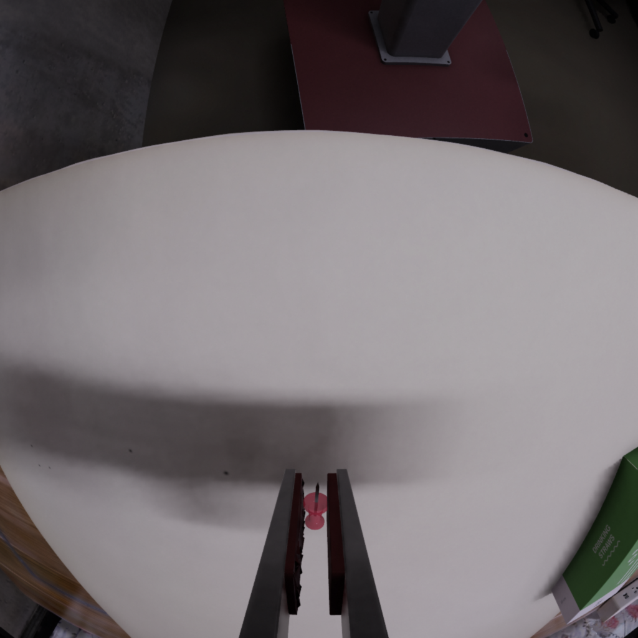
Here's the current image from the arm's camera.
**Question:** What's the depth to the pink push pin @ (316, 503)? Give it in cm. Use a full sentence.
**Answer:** Along the camera's viewing axis, the pink push pin @ (316, 503) is 9.1 cm out.

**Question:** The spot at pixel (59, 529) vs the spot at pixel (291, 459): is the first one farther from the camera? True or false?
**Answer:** true

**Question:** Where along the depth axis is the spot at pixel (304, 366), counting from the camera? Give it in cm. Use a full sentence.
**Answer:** The image puts the spot at pixel (304, 366) at a depth of 11.9 cm.

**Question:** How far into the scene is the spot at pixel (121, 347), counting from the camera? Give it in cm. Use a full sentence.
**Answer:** Looking through the camera, the spot at pixel (121, 347) is about 11.7 cm away.

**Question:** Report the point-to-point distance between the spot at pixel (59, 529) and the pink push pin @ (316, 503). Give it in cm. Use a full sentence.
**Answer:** Measured point to point, the spot at pixel (59, 529) and the pink push pin @ (316, 503) are 24.8 cm apart.

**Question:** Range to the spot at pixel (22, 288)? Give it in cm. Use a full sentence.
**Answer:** From the viewpoint of this photo, the spot at pixel (22, 288) is 11.0 cm away.

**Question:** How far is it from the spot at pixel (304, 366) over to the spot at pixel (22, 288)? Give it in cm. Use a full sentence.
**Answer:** The spot at pixel (304, 366) and the spot at pixel (22, 288) sit about 15.0 cm from each other.

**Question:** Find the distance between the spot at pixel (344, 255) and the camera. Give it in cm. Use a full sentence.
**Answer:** From the lens, the spot at pixel (344, 255) is about 10.9 cm away.

